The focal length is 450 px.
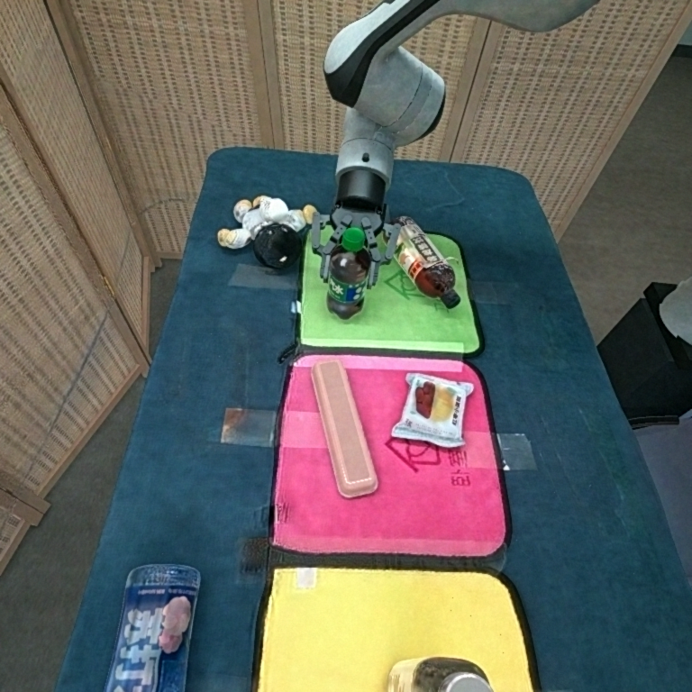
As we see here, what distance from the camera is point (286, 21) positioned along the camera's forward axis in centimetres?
107.5

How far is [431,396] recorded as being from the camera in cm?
62.9

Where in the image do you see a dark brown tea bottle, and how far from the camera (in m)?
(416, 244), 0.756 m

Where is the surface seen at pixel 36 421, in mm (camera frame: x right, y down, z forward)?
(-737, 179, 1079)

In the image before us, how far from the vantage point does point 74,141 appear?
111.0 cm

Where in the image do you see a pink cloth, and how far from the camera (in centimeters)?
(417, 476), 58.6 centimeters

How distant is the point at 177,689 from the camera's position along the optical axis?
1.329 ft

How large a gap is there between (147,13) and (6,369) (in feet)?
2.897

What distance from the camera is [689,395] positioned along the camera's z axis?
2.693ft

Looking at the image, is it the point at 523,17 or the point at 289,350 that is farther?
the point at 289,350

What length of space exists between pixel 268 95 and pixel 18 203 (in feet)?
2.239

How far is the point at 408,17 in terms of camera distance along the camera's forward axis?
1.675 ft

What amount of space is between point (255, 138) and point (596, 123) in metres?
0.968

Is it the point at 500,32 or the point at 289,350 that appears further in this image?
the point at 500,32

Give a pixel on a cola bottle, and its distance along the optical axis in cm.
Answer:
(341,289), 66.8 cm

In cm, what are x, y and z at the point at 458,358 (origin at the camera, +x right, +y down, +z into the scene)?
(17.4, 1.9, 70.2)

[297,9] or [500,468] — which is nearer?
[500,468]

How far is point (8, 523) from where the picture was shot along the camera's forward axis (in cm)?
109.0

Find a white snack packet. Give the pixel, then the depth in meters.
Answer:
(429,409), 0.615 meters

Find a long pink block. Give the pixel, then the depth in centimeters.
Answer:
[333, 374], 63.5 centimeters

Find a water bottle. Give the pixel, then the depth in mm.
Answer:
(154, 645), 407 mm

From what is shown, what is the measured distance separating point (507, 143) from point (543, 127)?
0.099 metres

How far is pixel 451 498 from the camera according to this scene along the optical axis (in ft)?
1.877
